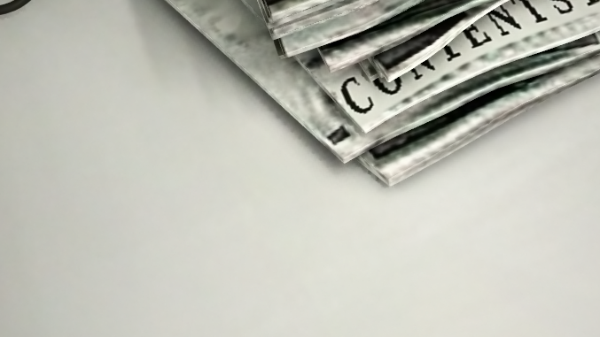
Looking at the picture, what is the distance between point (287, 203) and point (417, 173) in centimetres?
6.7

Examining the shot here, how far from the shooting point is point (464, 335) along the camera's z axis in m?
0.676

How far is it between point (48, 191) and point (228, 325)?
0.418 feet

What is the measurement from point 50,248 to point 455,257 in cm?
20.3

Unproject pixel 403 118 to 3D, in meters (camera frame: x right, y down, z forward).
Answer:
(0.052, -0.026, 0.729)

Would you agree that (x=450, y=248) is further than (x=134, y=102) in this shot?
No

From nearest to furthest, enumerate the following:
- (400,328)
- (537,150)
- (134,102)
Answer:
1. (400,328)
2. (537,150)
3. (134,102)

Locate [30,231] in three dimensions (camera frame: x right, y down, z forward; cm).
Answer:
(-13.7, 3.2, 73.7)

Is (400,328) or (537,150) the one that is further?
(537,150)

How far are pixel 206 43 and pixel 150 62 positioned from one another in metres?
0.033

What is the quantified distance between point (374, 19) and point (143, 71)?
14.3 cm

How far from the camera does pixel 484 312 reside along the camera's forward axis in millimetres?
681

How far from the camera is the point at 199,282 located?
70.8 cm

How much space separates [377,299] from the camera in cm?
69.2

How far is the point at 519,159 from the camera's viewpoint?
726mm

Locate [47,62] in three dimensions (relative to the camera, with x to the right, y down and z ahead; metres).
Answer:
(-0.139, -0.058, 0.796)

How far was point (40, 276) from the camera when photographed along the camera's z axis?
721mm

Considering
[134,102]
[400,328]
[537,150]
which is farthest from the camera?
[134,102]

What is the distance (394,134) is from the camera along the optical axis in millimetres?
727

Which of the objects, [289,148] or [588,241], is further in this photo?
[289,148]

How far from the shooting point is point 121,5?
0.813 meters

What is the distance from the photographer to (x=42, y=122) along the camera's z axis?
2.539 ft

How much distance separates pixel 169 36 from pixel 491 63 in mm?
182
